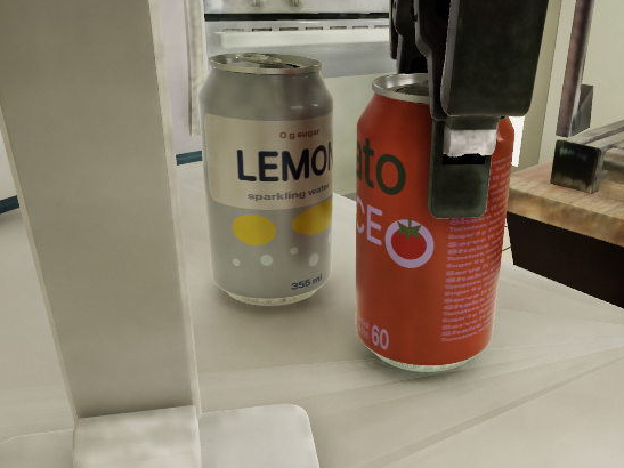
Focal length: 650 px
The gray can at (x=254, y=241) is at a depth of 329 millimeters.
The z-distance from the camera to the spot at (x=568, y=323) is 327 millimeters.
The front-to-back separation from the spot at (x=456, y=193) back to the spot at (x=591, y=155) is 271 millimeters.
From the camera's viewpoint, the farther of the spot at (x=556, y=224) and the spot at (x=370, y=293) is the spot at (x=556, y=224).
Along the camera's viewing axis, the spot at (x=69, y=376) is 192 millimeters out.
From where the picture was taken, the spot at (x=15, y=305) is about 355 millimeters away.
